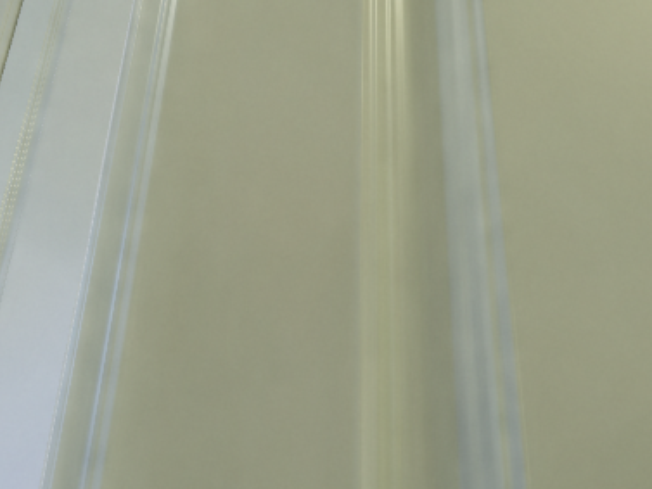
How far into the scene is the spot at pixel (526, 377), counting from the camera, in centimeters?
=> Approximately 20.1 centimeters.
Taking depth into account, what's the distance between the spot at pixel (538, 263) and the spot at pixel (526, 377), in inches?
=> That's roughly 1.1 inches.
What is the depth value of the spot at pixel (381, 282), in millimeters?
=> 213 millimeters or so.
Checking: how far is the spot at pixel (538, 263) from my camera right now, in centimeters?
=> The spot at pixel (538, 263) sits about 21.5 centimeters away.
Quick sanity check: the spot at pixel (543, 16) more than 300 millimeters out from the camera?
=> no
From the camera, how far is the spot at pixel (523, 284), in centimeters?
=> Roughly 21.2 centimeters from the viewpoint.
